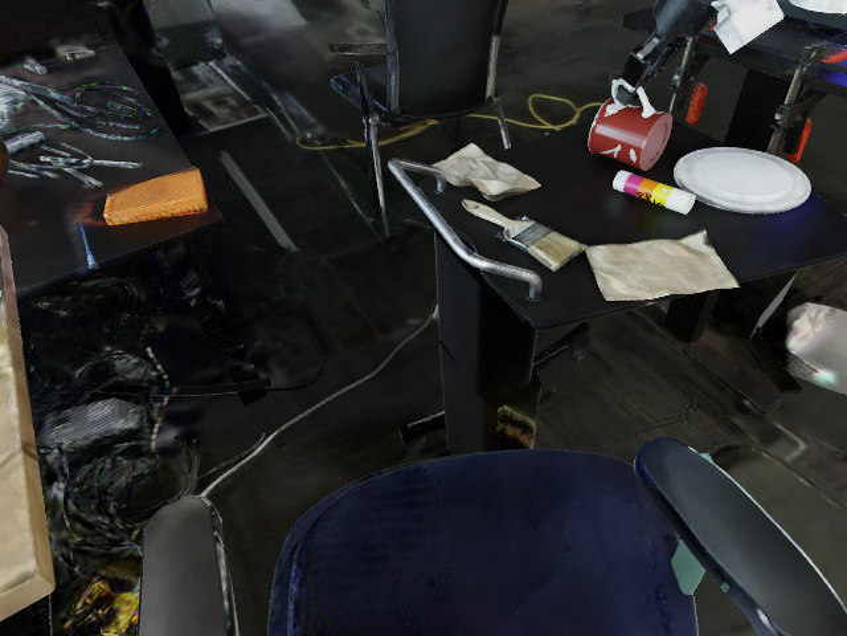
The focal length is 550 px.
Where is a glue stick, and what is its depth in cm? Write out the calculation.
Pixel: (654, 191)
Edges: (614, 178), (668, 196)
Apparent span = √((668 − 614)² + (196 − 178)²) = 57 px
Physical span ≈ 8.5 cm
Distance from the camera = focal length × physical span ÷ apparent span = 550 × 8.5 ÷ 57 = 82.0 cm
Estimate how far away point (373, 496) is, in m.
0.718
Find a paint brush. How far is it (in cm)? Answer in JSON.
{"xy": [539, 247], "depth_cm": 74.3}
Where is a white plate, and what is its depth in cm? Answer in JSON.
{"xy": [744, 172], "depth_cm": 84.7}
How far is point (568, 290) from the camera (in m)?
0.698
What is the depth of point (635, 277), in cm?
69.8
